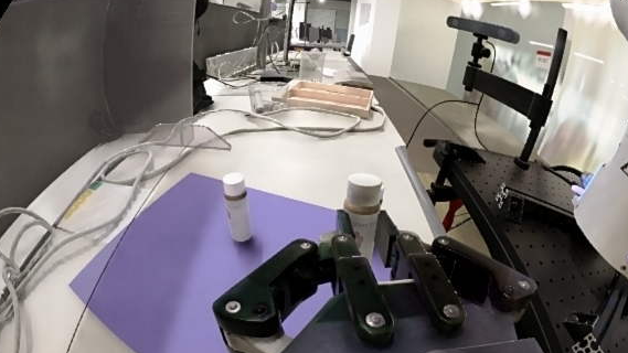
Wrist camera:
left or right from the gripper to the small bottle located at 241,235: Left
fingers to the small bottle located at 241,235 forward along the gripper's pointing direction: 8.2 centimeters
